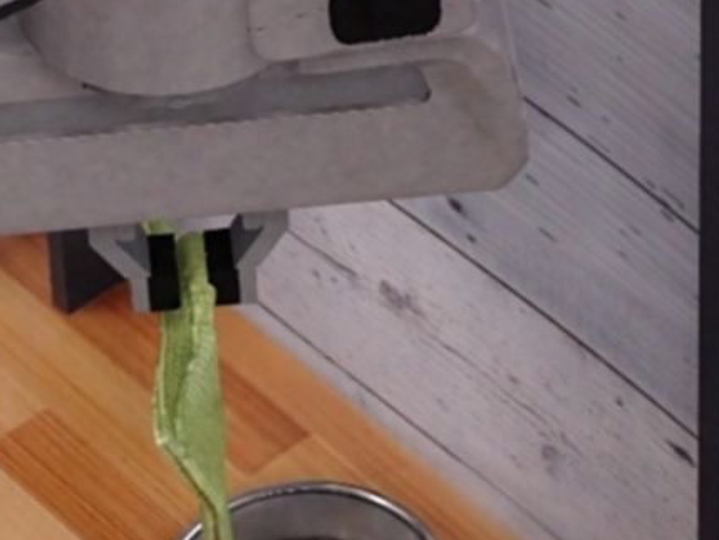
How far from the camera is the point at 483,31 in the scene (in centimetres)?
137.2

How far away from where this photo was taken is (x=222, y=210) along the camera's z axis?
1.416 meters

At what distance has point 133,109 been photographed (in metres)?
1.388

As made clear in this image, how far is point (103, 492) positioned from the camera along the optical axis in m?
1.686

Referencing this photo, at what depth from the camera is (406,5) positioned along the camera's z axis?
4.421 feet

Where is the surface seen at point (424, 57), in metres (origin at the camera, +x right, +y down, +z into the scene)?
(0.018, -0.060, 1.370)

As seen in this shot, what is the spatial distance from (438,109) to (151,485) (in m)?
0.329

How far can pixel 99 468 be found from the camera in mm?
1694

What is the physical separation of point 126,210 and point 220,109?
4.5 centimetres

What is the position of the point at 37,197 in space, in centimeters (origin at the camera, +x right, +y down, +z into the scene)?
(-9.3, -2.1, 140.5)

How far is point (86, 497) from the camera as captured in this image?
1685 millimetres

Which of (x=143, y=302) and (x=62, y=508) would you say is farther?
(x=62, y=508)

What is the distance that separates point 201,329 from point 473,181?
3.84 inches

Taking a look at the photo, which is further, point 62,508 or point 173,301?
point 62,508

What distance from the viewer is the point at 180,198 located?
55.53 inches

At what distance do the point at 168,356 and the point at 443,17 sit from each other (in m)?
0.158

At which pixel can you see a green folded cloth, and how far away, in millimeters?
[195,456], 1447 millimeters
